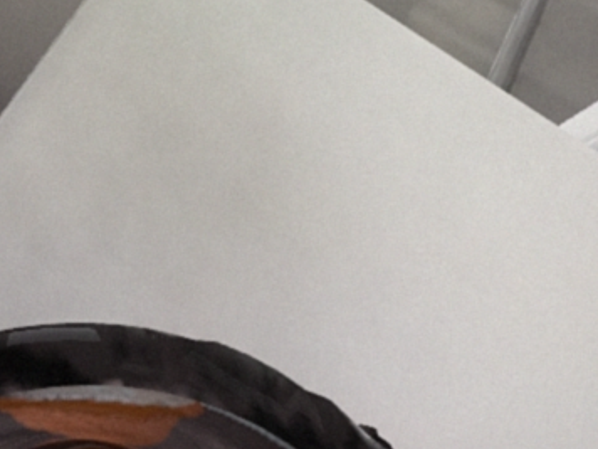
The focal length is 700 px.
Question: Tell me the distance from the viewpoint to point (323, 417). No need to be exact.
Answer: About 17 cm.

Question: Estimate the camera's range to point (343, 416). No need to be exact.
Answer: That's 18 cm.

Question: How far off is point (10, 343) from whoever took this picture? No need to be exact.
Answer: Estimated at 15 cm.

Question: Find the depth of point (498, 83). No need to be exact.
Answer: About 146 cm.

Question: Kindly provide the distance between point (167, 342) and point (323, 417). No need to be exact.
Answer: About 4 cm, straight-line.

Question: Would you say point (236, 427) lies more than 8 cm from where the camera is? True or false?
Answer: True

